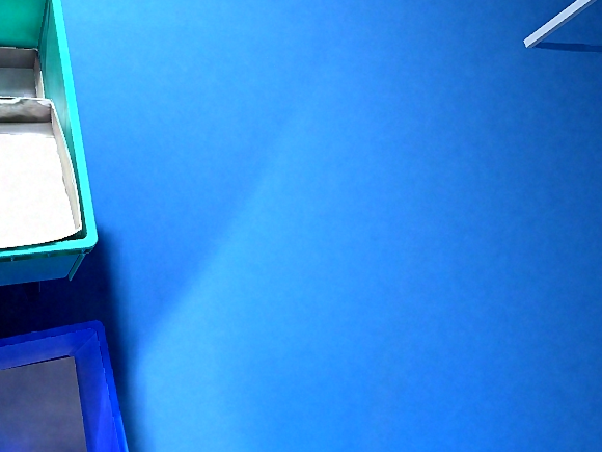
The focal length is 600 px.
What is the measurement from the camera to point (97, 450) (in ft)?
4.68

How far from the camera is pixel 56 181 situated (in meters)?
1.05

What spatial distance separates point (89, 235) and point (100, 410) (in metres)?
0.54

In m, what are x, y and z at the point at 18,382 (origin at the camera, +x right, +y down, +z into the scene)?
(-0.696, 0.381, 1.456)

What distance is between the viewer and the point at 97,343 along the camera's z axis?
1.28 m

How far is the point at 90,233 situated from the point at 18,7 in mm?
494

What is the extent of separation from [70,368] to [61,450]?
0.19 m

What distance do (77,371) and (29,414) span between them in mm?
145

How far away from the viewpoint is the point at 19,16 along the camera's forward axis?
115.8 centimetres

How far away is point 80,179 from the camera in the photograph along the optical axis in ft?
3.32

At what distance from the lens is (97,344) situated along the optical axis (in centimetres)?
128.1

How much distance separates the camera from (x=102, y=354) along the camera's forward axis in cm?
126.0

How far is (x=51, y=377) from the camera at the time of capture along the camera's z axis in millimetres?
1494

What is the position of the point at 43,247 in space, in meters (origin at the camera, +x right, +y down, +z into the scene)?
(-0.415, 0.034, 0.949)

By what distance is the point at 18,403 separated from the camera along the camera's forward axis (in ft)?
4.73

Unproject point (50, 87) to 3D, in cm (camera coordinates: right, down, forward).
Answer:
(-50.8, -27.7, 118.8)
